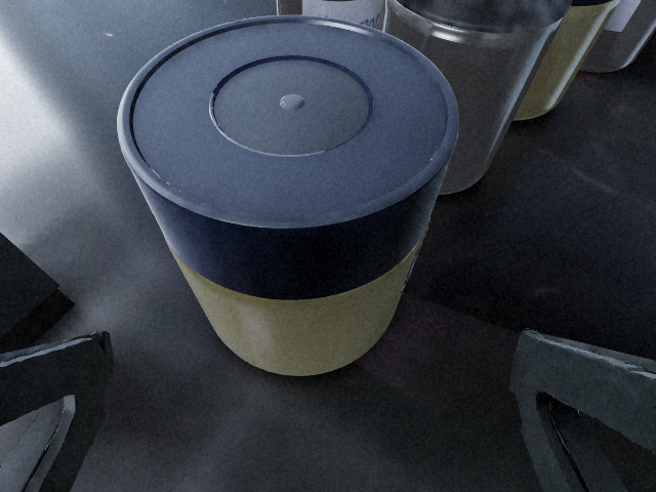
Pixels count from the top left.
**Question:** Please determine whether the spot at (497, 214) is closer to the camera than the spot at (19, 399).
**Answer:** No.

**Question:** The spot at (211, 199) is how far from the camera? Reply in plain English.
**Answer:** In this image, the depth of the spot at (211, 199) is roughly 8.3 cm.

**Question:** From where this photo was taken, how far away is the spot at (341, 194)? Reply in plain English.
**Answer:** From the look of it, the spot at (341, 194) is 8.4 cm from the camera.

